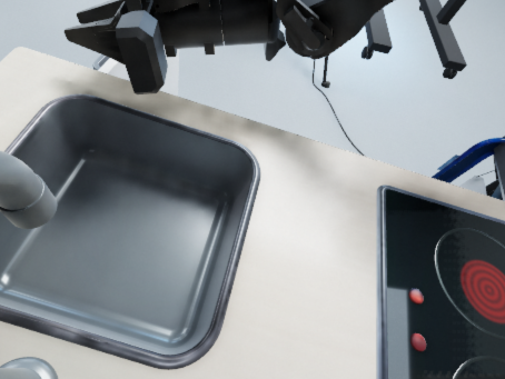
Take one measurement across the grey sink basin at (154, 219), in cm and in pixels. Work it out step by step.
Real span ≈ 21.8 cm
Edges: (56, 338), (127, 106)
Span in the image = sqrt((127 - 56)^2 + (338 - 106)^2) = 243 px
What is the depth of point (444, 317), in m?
0.28
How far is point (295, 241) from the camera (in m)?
0.30
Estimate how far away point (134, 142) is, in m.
0.37
